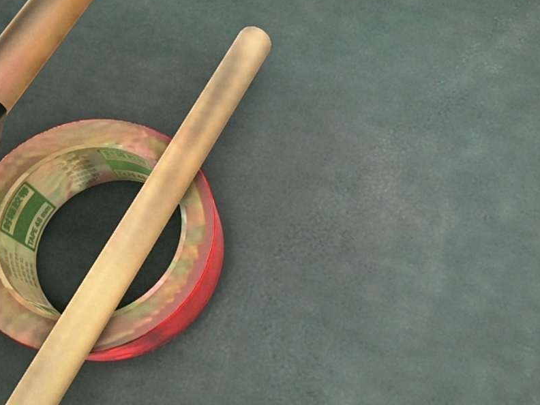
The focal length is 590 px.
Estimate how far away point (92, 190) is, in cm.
29.9
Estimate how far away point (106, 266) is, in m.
0.230
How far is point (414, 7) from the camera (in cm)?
35.9
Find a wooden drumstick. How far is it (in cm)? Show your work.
Location: (99, 298)
Opposite edges: (126, 212), (160, 233)
Size in pixels = √((160 - 126)² + (233 - 212)²) = 40 px
True size ≈ 1.6 cm
Distance = focal length · true size / size in pixels = 590 · 1.6 / 40 = 23.6 cm
